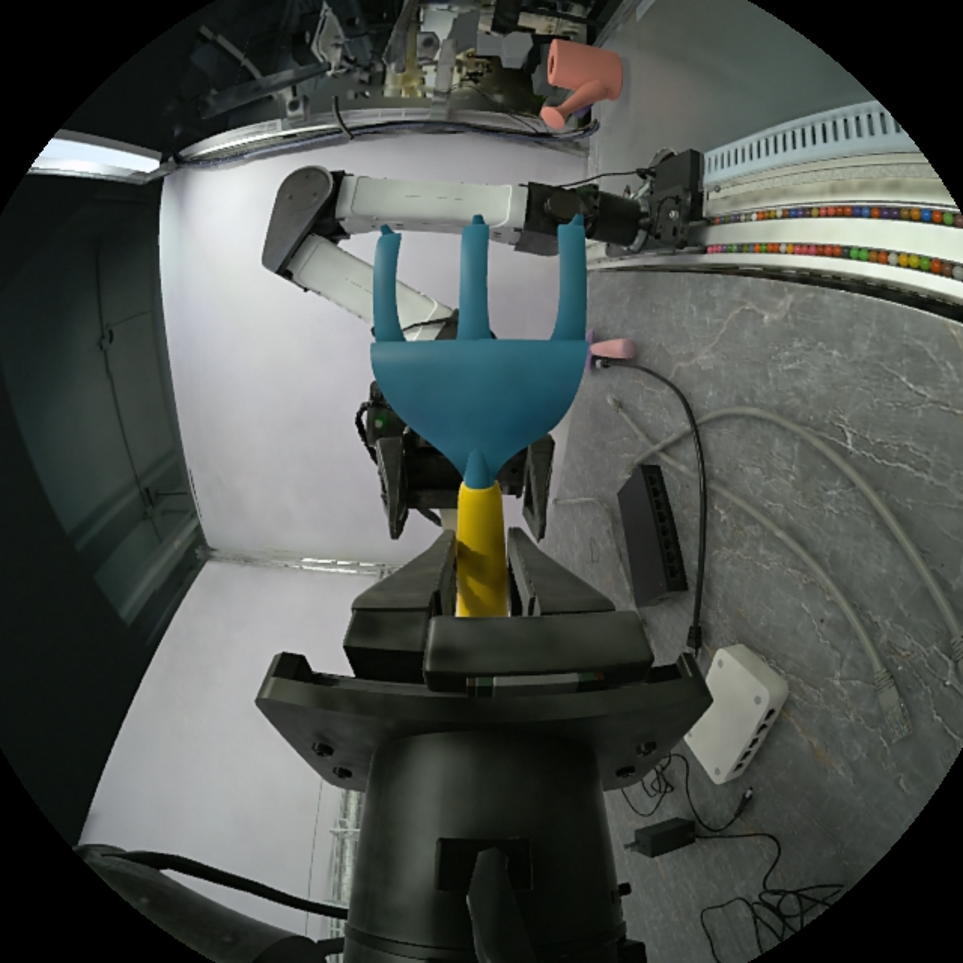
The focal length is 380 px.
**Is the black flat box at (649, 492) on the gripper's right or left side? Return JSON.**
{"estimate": "right"}

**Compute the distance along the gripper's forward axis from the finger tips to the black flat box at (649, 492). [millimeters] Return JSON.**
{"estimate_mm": 185}

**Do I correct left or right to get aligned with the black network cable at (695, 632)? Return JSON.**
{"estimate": "right"}

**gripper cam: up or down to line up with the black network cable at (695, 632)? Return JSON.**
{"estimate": "down"}

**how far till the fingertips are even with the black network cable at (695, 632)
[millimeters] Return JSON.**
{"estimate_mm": 51}

